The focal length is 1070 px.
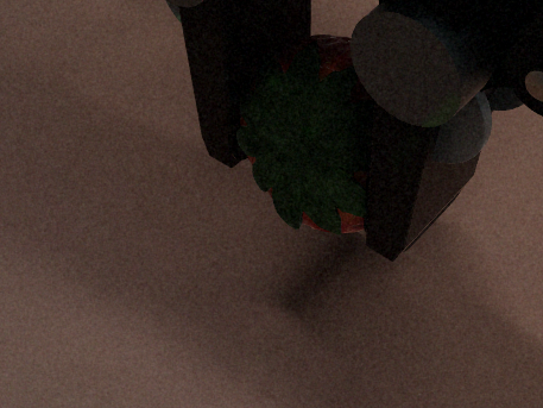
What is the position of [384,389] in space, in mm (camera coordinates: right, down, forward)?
(20, 32, 187)

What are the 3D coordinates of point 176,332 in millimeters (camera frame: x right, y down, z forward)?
(-17, 23, 197)

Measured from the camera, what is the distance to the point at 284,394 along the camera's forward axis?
18.7 cm

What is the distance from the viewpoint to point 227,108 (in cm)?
18.1

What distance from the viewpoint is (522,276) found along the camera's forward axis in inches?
7.93

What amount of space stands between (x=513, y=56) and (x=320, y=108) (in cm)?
4.5

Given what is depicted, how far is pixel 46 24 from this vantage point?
25.7cm

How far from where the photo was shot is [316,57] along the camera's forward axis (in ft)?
0.562

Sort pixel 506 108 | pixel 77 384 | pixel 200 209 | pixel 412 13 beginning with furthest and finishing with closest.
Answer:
pixel 200 209, pixel 77 384, pixel 506 108, pixel 412 13

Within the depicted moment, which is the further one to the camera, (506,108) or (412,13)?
(506,108)

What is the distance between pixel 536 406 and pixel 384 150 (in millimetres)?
57

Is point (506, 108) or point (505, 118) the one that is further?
point (505, 118)

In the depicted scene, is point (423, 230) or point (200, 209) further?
point (200, 209)

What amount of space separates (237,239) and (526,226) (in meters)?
0.057

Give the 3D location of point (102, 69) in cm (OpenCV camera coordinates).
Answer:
(-3.8, -3.1, 24.5)

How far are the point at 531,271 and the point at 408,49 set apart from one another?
0.079 m

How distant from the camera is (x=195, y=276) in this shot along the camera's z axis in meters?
0.205

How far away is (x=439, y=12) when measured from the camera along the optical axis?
134mm

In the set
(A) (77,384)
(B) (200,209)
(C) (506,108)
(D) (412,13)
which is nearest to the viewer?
(D) (412,13)

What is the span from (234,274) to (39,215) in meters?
0.043

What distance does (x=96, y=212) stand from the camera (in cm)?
21.7

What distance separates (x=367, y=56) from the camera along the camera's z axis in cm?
14.3

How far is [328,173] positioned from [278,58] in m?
0.022
